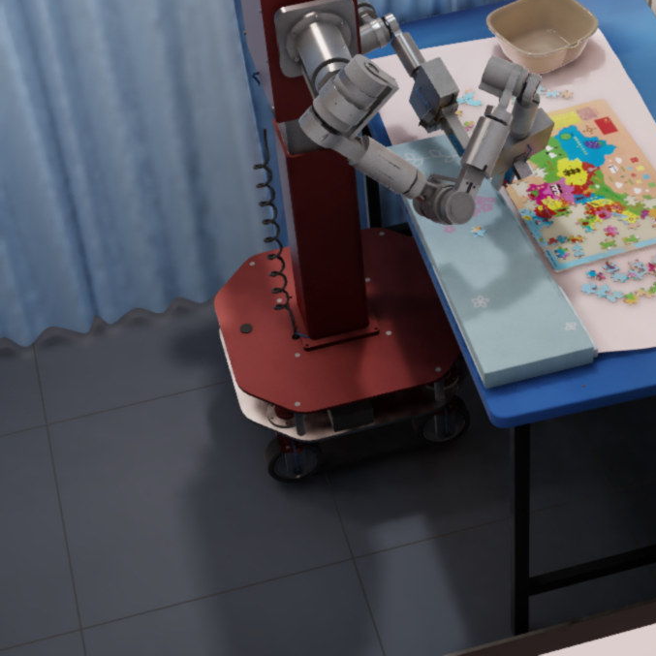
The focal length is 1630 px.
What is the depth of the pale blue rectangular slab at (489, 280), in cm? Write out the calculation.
Physical size ≈ 20.1 cm
Edge pixels: (446, 299), (541, 258)
Apparent size = √((541 − 446)² + (299 − 258)²) = 103 px
Distance = focal length × physical size / apparent size = 1630 × 20.1 / 103 = 318.1 cm
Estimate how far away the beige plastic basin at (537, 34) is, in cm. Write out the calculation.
Physical size ≈ 20.5 cm
Edge pixels: (502, 50), (587, 8)
Apparent size = √((587 − 502)² + (50 − 8)²) = 95 px
Distance = focal length × physical size / apparent size = 1630 × 20.5 / 95 = 351.7 cm
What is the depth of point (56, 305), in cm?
404.4
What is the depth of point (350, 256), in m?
3.439
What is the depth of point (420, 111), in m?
3.278
